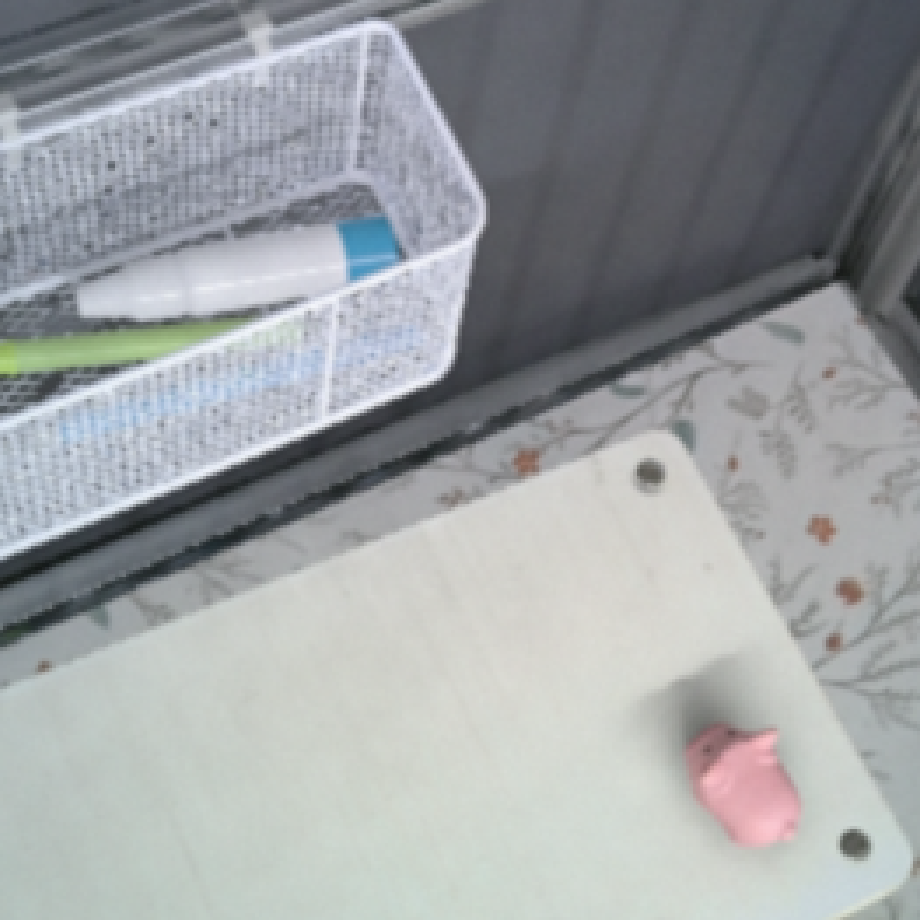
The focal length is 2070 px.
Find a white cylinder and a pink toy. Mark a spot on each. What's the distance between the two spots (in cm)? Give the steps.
White cylinder: at (204, 274), depth ≈ 78.7 cm
Pink toy: at (771, 806), depth ≈ 72.3 cm
Offset across the image ≈ 28.0 cm
Depth offset = 78.7 − 72.3 = 6.4 cm
Straight-line distance = √(offset across the image² + depth offset²) = √(28.0² + 6.4²) = 28.7 cm
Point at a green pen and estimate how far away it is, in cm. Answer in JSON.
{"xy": [110, 344], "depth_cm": 78.5}
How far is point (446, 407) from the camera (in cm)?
122.1
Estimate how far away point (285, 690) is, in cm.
74.9
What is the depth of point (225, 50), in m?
0.738
